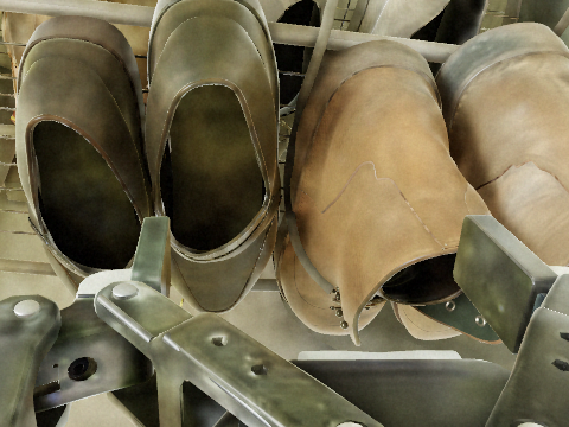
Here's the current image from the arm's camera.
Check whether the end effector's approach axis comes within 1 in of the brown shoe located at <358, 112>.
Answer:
nope
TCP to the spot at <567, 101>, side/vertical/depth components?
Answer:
6.6 in to the right; 0.3 in up; 5.7 in forward
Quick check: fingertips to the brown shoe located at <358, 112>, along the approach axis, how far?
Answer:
6.7 in
